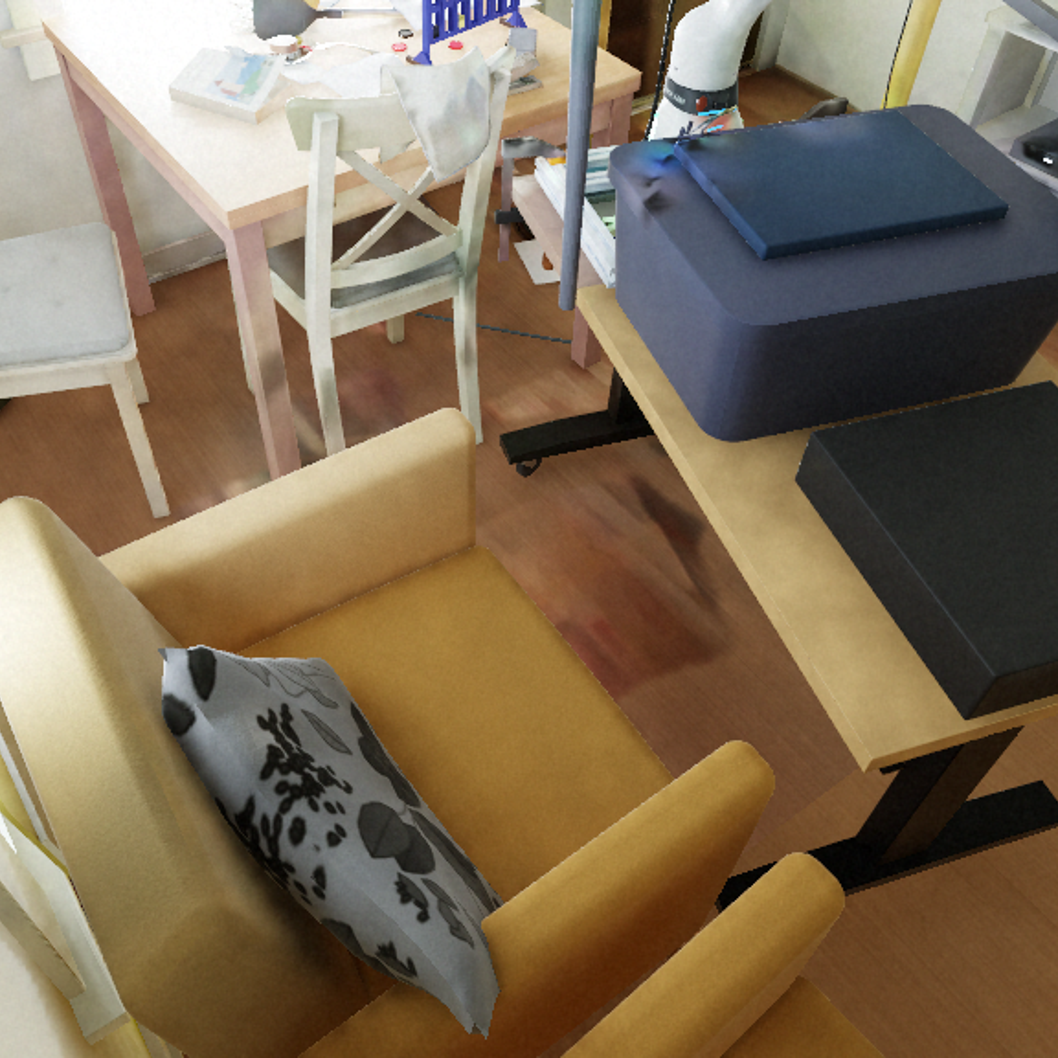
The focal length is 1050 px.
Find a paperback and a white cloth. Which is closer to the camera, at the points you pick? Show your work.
Paperback: pixel (250, 78), depth ~ 195.2 cm
White cloth: pixel (441, 118), depth ~ 169.6 cm
Compare the depths: 169.6 < 195.2
Answer: white cloth
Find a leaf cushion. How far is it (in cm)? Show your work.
Pixel: (333, 776)
Edge pixels: (207, 646), (488, 1030)
Size in pixels = sqrt((488 - 207)**2 + (1030 - 646)**2) = 476 px
Actual size ~ 46.9 cm
Distance from the camera = focal length * actual size / size in pixels = 1050 * 46.9 / 476 = 103.5 cm
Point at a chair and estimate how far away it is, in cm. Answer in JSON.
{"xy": [375, 120], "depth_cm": 168.5}
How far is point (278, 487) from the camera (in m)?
1.429
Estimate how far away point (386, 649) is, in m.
1.513
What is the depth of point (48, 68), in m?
2.328
